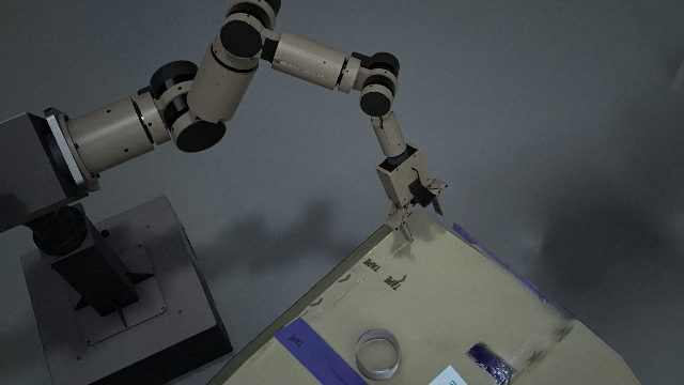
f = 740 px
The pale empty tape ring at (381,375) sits 1.38 metres from the camera.
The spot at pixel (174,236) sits 2.34 metres from the camera.
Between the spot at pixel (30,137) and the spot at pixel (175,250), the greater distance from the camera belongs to the spot at pixel (175,250).
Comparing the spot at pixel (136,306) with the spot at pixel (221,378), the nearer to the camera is the spot at pixel (221,378).
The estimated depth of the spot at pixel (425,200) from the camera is 1.34 metres.
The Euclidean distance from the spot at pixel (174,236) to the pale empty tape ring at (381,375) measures 1.15 metres.
